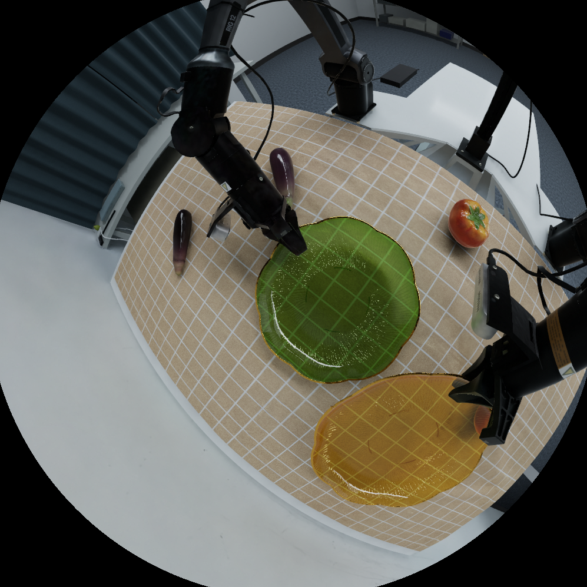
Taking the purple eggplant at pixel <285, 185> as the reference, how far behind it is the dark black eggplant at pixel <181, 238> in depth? 63 mm
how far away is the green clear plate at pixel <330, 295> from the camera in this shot 329 mm
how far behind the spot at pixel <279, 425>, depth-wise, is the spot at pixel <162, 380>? 98 mm
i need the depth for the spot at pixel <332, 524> 287 mm
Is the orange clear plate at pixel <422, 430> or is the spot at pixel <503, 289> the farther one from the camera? The orange clear plate at pixel <422, 430>
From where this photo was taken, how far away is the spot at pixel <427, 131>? 318 mm
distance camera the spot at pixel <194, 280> 439 mm
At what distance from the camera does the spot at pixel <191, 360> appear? 424 mm
